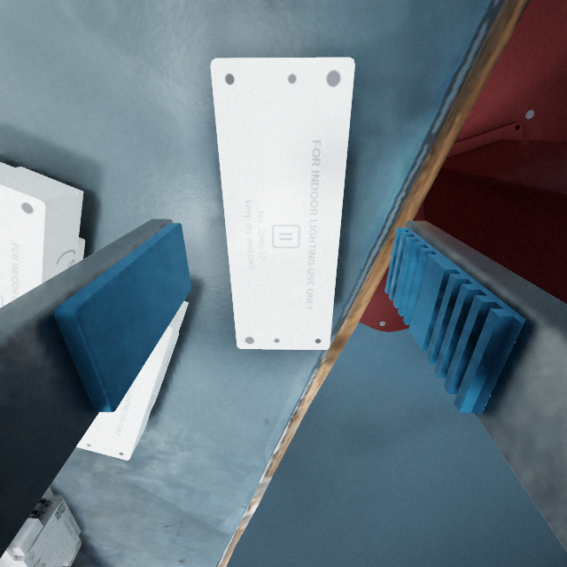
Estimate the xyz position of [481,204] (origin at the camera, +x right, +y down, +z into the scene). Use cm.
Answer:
(22.3, -8.9, 32.7)

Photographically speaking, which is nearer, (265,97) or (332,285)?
(265,97)

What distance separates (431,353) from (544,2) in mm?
595

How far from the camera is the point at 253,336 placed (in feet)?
0.374

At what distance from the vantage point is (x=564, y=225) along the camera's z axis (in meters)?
0.226

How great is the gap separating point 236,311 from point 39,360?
7.2 cm

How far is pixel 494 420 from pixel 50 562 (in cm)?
30.8

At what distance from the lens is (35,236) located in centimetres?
9.7

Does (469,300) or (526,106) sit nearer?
(469,300)

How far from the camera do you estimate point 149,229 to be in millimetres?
73

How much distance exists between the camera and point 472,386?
4.8cm

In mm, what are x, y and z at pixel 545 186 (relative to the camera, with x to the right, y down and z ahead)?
(231, -86, 256)

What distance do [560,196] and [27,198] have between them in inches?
13.35

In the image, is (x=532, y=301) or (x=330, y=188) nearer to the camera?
(x=532, y=301)

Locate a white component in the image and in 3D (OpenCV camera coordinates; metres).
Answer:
(283, 300), at (0.000, 0.006, 0.106)

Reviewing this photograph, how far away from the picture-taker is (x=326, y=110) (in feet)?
0.259

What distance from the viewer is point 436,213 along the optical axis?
453mm

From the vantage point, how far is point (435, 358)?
6.0cm
